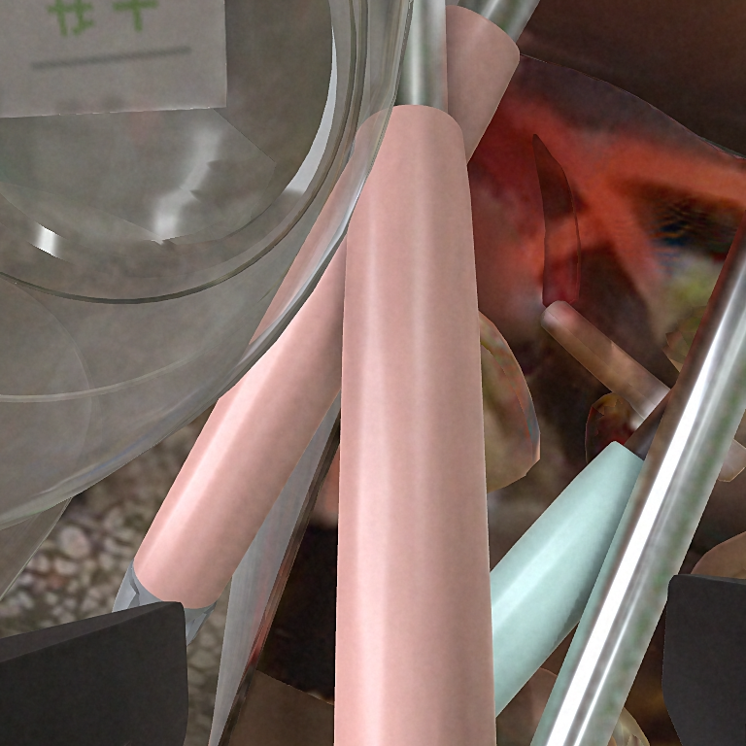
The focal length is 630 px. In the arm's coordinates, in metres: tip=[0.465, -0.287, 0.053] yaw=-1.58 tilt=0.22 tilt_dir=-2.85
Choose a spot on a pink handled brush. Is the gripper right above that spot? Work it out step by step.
Pink handled brush: pixel (398, 570)
Spot straight below the gripper: (394, 491)
Error right in the image ≈ 0.000 m
Error up in the image ≈ -0.010 m
Image right, in the arm's axes = (cos(yaw), sin(yaw)) = (cos(-1.58), sin(-1.58)) = (-0.009, -1.000)
Image up, in the arm's axes = (-sin(yaw), cos(yaw)) = (1.000, -0.009)
Move = error right * image right + error up * image up = 0.000 * (-0.009, -1.000) + (-0.010) * (1.000, -0.009) = (-0.010, 0.000) m
Target = tip + move = (0.465, -0.287) + (-0.010, 0.000) = (0.455, -0.287) m
Distance to move = sqrt((-0.010)^2 + 0.000^2) = 0.010 m
Lined up (within 0.02 m)? 0.010 < 0.02, so yes
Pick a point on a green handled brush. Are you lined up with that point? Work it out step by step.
Green handled brush: pixel (703, 388)
Spot straight below the gripper: (394, 491)
Error right in the image ≈ 0.074 m
Error up in the image ≈ 0.000 m
Image right, in the arm's axes = (cos(yaw), sin(yaw)) = (cos(-1.58), sin(-1.58)) = (-0.009, -1.000)
Image up, in the arm's axes = (-sin(yaw), cos(yaw)) = (1.000, -0.009)
Move = error right * image right + error up * image up = 0.074 * (-0.009, -1.000) + 0.000 * (1.000, -0.009) = (-0.001, -0.074) m
Target = tip + move = (0.465, -0.287) + (-0.001, -0.074) = (0.464, -0.361) m
Distance to move = sqrt((-0.001)^2 + (-0.074)^2) = 0.074 m
Lined up (within 0.02 m)? 0.074 >= 0.02, so no
